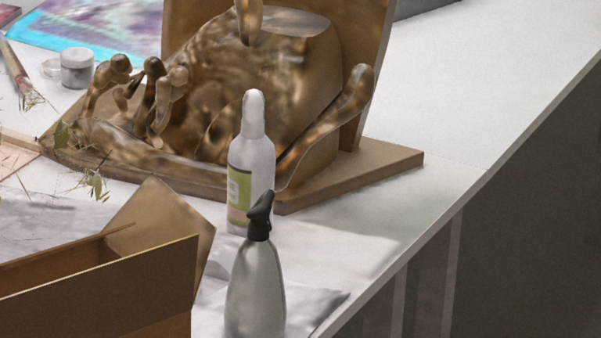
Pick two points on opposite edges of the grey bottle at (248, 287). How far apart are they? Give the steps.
Actual size ≈ 7.5 cm
Edge pixels: (227, 287), (284, 287)
Apparent size = 284 − 227 = 57 px
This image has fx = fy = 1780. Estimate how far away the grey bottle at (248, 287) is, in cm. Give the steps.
Depth = focal length × actual size / apparent size = 1780 × 7.5 / 57 = 234.2 cm
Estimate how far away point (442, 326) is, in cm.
311.5
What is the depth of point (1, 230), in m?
2.574
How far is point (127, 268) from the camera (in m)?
1.960
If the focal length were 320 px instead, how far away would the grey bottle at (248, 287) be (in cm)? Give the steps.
Depth = focal length × actual size / apparent size = 320 × 7.5 / 57 = 42.1 cm
